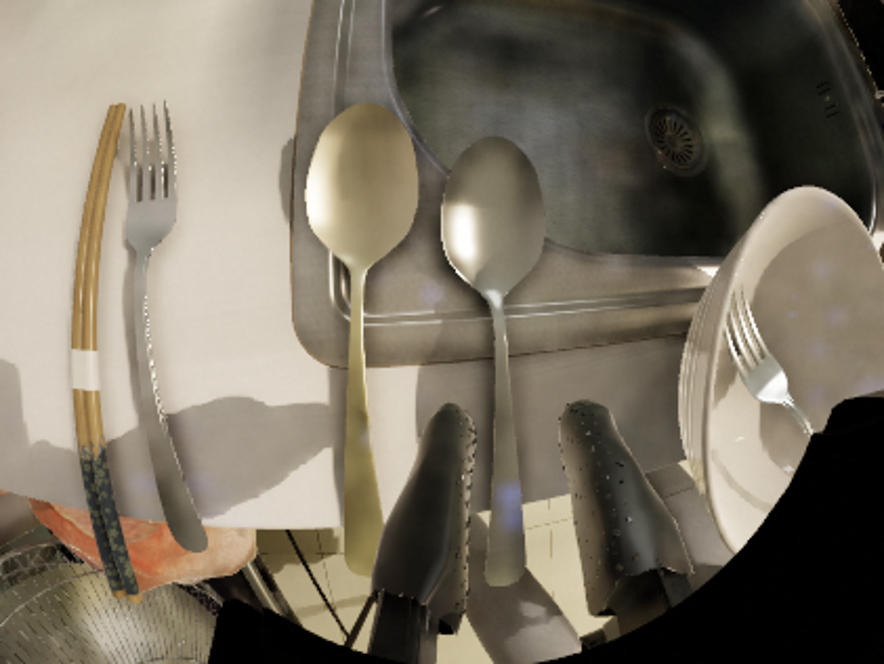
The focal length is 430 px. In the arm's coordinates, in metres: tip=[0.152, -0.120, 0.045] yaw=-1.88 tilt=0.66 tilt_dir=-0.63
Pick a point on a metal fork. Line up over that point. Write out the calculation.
Metal fork: at (162, 215)
Where the gripper would land: (473, 387)
Gap right in the picture ≈ -0.134 m
Gap up in the picture ≈ 0.065 m
Picture right, in the arm's axes = (cos(yaw), sin(yaw)) = (cos(-1.88), sin(-1.88)) = (-0.304, -0.953)
Picture up, in the arm's axes = (-sin(yaw), cos(yaw)) = (0.953, -0.304)
Move = gap right * picture right + gap up * picture up = -0.134 * (-0.304, -0.953) + 0.065 * (0.953, -0.304) = (0.103, 0.108) m
Target = tip + move = (0.152, -0.120) + (0.103, 0.108) = (0.255, -0.012) m
Length of the move = sqrt(0.103^2 + 0.108^2) = 0.149 m
Lined up before moving (within 0.02 m)? 0.149 >= 0.02, so no
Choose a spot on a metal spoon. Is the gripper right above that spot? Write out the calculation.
Metal spoon: at (370, 217)
Where the gripper would land: (473, 387)
Gap right in the picture ≈ -0.042 m
Gap up in the picture ≈ 0.066 m
Picture right, in the arm's axes = (cos(yaw), sin(yaw)) = (cos(-1.88), sin(-1.88)) = (-0.304, -0.953)
Picture up, in the arm's axes = (-sin(yaw), cos(yaw)) = (0.953, -0.304)
Move = gap right * picture right + gap up * picture up = -0.042 * (-0.304, -0.953) + 0.066 * (0.953, -0.304) = (0.076, 0.020) m
Target = tip + move = (0.152, -0.120) + (0.076, 0.020) = (0.228, -0.100) m
Length of the move = sqrt(0.076^2 + 0.020^2) = 0.079 m
Lined up (within 0.02 m)? 0.079 >= 0.02, so no
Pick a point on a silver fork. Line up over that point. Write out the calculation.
Silver fork: at (771, 377)
Where the gripper would land: (473, 387)
Gap right in the picture ≈ 0.147 m
Gap up in the picture ≈ -0.004 m
Picture right, in the arm's axes = (cos(yaw), sin(yaw)) = (cos(-1.88), sin(-1.88)) = (-0.304, -0.953)
Picture up, in the arm's axes = (-sin(yaw), cos(yaw)) = (0.953, -0.304)
Move = gap right * picture right + gap up * picture up = 0.147 * (-0.304, -0.953) + (-0.004) * (0.953, -0.304) = (-0.049, -0.139) m
Target = tip + move = (0.152, -0.120) + (-0.049, -0.139) = (0.103, -0.259) m
Length of the move = sqrt((-0.049)^2 + (-0.139)^2) = 0.147 m
Lined up before moving (within 0.02 m)? 0.147 >= 0.02, so no
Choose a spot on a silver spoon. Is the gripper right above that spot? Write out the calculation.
Silver spoon: at (475, 244)
Where the gripper would land: (473, 387)
Gap right in the picture ≈ 0.000 m
Gap up in the picture ≈ 0.058 m
Picture right, in the arm's axes = (cos(yaw), sin(yaw)) = (cos(-1.88), sin(-1.88)) = (-0.304, -0.953)
Picture up, in the arm's axes = (-sin(yaw), cos(yaw)) = (0.953, -0.304)
Move = gap right * picture right + gap up * picture up = 0.000 * (-0.304, -0.953) + 0.058 * (0.953, -0.304) = (0.055, -0.018) m
Target = tip + move = (0.152, -0.120) + (0.055, -0.018) = (0.207, -0.138) m
Length of the move = sqrt(0.055^2 + (-0.018)^2) = 0.058 m
Lined up (within 0.02 m)? 0.058 >= 0.02, so no
